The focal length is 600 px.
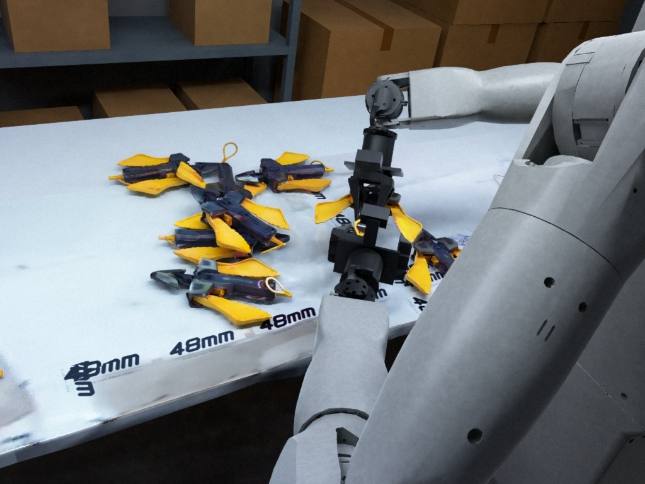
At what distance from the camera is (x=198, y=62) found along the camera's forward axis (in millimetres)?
2690

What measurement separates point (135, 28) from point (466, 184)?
4.887ft

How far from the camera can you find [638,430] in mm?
676

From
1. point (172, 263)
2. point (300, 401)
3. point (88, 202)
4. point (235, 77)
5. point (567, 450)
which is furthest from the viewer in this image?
point (235, 77)

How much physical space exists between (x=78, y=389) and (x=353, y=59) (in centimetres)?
192.8

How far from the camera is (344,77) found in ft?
8.16

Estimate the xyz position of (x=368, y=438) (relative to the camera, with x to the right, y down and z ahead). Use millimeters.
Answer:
(33, 141, 434)

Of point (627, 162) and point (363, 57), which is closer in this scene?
point (627, 162)

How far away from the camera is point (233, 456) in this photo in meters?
1.63

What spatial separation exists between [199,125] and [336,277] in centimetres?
67.3

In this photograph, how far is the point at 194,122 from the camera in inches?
62.25

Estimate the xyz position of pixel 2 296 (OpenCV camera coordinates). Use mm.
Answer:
(-515, 88, 974)

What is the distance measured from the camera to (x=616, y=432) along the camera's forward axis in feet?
2.31

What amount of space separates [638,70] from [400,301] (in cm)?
71.5

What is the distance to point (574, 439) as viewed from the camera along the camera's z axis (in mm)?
766

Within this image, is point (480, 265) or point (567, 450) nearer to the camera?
point (480, 265)

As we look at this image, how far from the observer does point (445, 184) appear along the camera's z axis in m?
1.49
